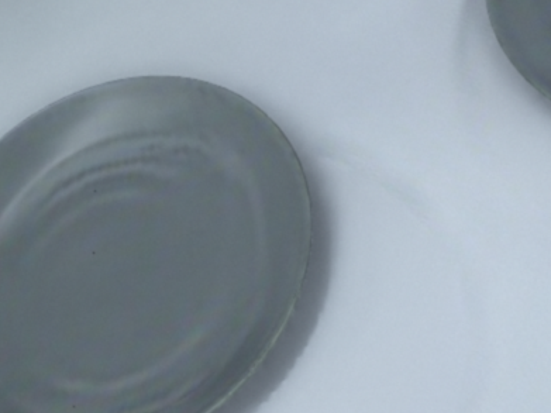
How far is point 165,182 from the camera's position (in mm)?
881

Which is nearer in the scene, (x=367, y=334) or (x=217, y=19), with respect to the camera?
(x=367, y=334)

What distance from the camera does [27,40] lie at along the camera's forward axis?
37.70 inches

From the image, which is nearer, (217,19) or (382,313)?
(382,313)

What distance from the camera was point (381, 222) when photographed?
838 millimetres

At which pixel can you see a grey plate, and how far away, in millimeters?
(181, 292), 850 millimeters

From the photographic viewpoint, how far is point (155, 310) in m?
0.85

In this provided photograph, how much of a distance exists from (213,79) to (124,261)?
0.10 metres

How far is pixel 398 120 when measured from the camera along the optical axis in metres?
0.86

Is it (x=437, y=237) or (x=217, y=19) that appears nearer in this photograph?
(x=437, y=237)

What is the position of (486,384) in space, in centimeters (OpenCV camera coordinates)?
(8.2, 6.9, 78.4)

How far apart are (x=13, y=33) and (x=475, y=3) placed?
0.23 metres

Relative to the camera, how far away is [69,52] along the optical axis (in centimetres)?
94.4

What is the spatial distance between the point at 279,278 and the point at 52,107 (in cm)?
14.6

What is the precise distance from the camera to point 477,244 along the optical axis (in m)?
0.82

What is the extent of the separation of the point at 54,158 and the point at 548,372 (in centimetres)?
25.4

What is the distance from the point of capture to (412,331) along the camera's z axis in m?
0.81

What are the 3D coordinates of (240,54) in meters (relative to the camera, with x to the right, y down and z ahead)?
(-0.016, -0.069, 0.909)
